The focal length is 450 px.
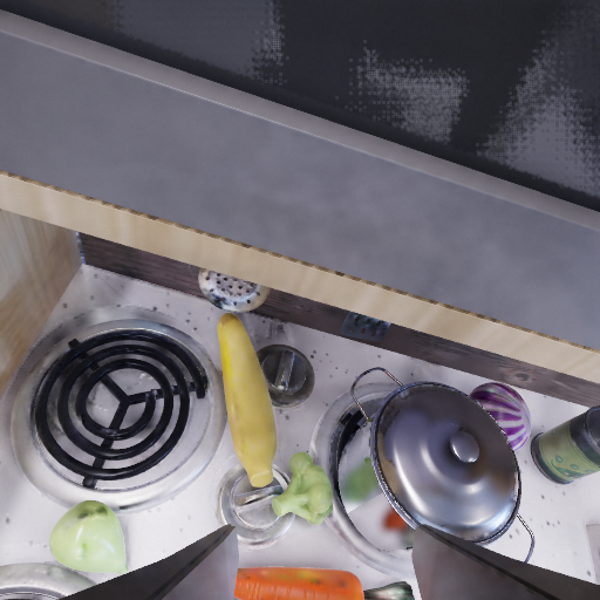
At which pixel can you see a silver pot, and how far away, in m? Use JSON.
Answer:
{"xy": [374, 519], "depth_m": 0.261}

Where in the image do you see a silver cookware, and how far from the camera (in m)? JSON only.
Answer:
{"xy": [438, 440], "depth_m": 0.250}

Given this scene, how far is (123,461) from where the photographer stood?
0.942 ft

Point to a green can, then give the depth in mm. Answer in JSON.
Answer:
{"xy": [566, 461], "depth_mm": 346}

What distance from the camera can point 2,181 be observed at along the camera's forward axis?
0.328ft

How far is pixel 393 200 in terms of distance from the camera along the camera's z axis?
8.8cm

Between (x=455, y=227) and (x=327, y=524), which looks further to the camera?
(x=327, y=524)

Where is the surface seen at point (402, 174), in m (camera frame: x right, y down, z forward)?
(0.019, -0.023, 0.083)

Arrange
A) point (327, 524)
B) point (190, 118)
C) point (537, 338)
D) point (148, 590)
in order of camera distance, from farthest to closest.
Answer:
point (327, 524) > point (537, 338) > point (190, 118) > point (148, 590)

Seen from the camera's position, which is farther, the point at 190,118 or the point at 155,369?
the point at 155,369

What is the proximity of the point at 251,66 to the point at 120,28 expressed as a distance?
0.023m

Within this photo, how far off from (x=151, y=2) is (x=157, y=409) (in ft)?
0.913

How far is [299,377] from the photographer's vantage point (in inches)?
13.71

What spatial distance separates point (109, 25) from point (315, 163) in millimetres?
41

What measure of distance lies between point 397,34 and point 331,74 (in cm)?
1.2

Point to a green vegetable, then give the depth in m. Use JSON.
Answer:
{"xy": [69, 541], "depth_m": 0.236}

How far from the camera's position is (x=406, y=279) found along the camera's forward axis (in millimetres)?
104

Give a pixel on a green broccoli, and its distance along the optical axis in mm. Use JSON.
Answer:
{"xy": [316, 505], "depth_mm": 276}

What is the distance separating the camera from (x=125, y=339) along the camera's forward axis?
32.5 centimetres

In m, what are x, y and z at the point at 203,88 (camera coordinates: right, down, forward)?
(-0.017, -0.037, 0.079)

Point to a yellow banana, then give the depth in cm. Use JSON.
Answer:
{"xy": [240, 359], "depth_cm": 32.2}

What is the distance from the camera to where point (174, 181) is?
0.092 metres

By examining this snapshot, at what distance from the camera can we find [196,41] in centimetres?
7.6
